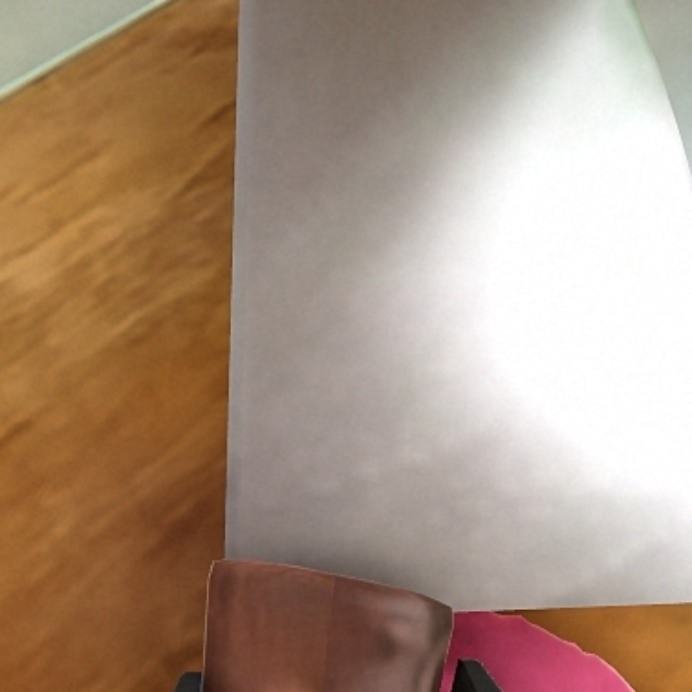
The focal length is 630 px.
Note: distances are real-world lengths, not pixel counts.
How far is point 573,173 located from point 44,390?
142 mm

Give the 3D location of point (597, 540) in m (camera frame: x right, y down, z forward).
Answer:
(0.043, 0.033, 0.117)

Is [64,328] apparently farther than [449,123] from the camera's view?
Yes

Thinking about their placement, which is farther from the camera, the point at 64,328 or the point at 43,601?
the point at 64,328

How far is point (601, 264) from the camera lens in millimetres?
135

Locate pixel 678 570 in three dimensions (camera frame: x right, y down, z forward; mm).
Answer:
(56, 38, 117)

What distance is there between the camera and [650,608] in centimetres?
16.3

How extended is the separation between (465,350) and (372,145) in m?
0.050

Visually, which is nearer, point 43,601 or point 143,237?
point 43,601

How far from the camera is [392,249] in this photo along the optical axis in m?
0.132

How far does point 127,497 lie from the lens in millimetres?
158

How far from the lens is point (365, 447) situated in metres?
0.118

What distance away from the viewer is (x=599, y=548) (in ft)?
0.381

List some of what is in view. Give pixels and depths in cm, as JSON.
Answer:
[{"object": "steel cleaver", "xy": [506, 447], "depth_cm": 12.0}]

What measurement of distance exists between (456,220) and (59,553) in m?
0.123

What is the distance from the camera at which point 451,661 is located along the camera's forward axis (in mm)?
136

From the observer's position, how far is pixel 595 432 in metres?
0.123

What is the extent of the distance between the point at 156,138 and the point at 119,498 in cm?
11.3
